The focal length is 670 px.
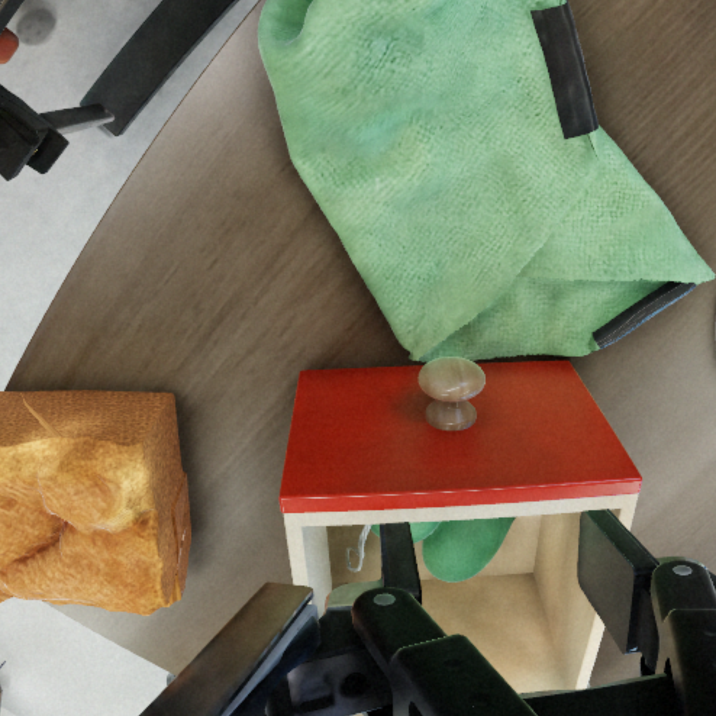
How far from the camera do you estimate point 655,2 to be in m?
0.212

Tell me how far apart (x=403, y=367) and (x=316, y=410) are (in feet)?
0.157

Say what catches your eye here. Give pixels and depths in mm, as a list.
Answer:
- green cloth (479,167): 234 mm
- orange-brown block (63,484): 233 mm

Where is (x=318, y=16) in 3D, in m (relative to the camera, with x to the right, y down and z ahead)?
(-0.011, -0.093, 0.165)

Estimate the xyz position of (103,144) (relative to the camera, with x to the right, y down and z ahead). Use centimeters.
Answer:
(-37.7, -32.1, 91.3)

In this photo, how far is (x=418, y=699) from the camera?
0.085 m

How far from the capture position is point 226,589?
0.330 metres

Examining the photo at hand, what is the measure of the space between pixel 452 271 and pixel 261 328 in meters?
0.080

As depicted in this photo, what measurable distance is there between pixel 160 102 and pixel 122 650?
1.155 m

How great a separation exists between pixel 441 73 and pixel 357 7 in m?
0.043

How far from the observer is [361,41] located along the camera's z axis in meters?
0.170

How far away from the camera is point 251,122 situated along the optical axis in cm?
23.4

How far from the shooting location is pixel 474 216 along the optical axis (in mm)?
242

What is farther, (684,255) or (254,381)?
(254,381)

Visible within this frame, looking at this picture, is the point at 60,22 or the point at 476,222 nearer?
the point at 476,222

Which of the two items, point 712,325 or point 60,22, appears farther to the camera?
point 60,22

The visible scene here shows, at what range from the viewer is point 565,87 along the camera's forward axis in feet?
0.703

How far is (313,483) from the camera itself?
20.2cm
